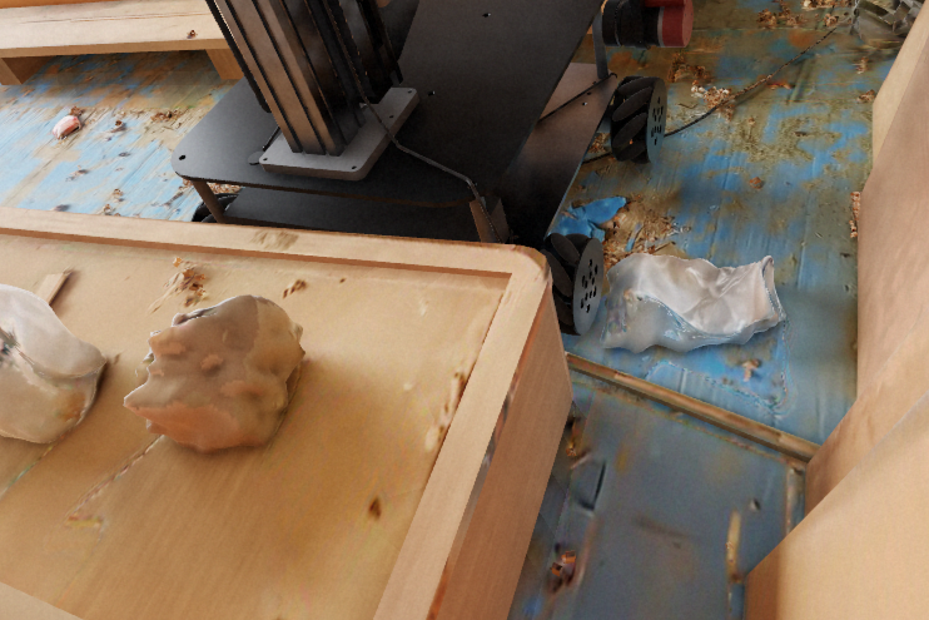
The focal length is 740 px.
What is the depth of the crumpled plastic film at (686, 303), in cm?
102.8
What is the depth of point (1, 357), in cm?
79.8
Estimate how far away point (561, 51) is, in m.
1.09
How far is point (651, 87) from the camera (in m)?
1.27
